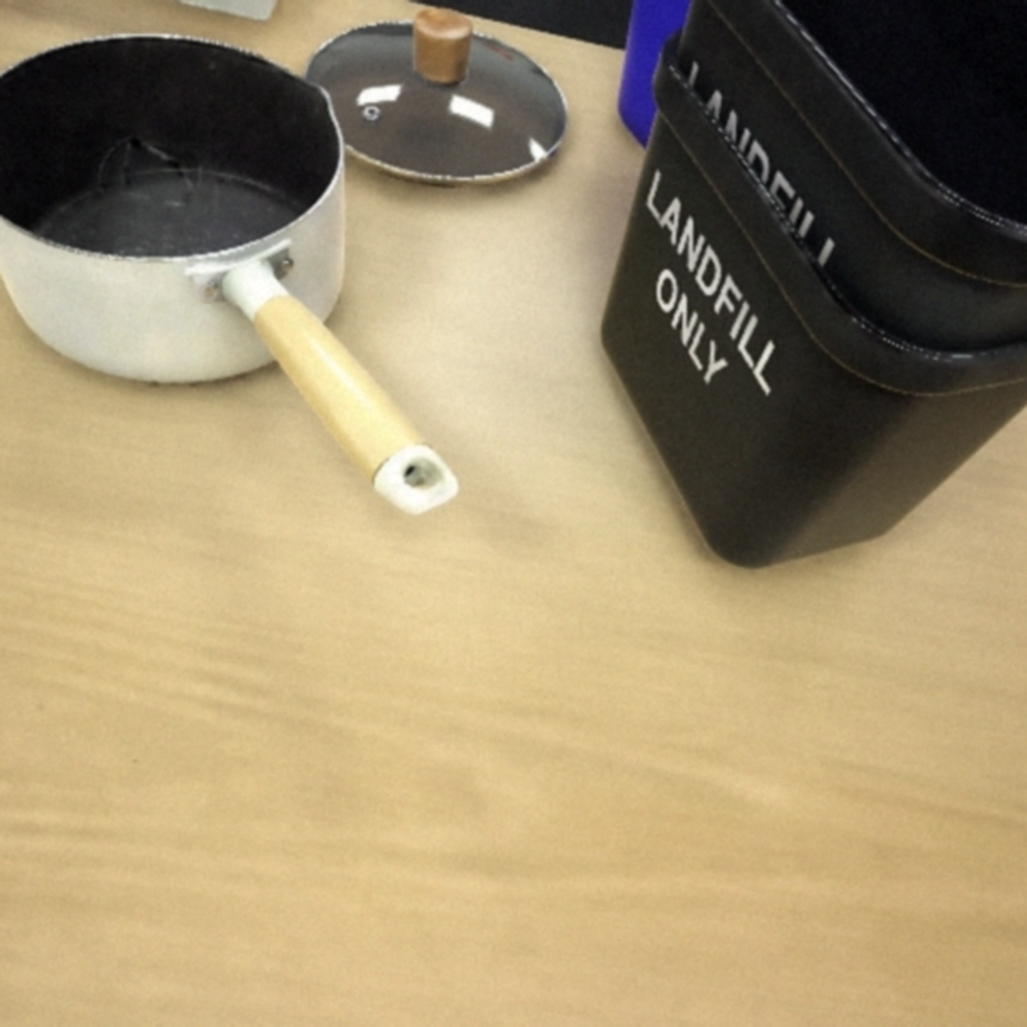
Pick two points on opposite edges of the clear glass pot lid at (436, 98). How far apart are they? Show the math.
Actual size ≈ 10.6 cm
Opposite edges: (415, 16), (460, 188)
Size in the image = √((460 − 415)² + (188 − 16)²) = 178 px
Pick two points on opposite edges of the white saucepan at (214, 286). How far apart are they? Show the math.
Actual size ≈ 14.2 cm
Opposite edges: (47, 342), (344, 244)
Size in the image = √((344 − 47)² + (342 − 244)²) = 313 px
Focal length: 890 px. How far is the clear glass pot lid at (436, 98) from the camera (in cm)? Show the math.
Depth = focal length × actual size / size in the image = 890 × 10.6 / 178 = 53.0 cm
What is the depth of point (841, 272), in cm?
27.9
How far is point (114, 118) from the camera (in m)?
0.461
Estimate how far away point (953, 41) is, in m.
0.355
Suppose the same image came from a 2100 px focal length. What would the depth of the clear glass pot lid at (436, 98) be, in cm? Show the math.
Depth = focal length × actual size / size in the image = 2100 × 10.6 / 178 = 125.1 cm
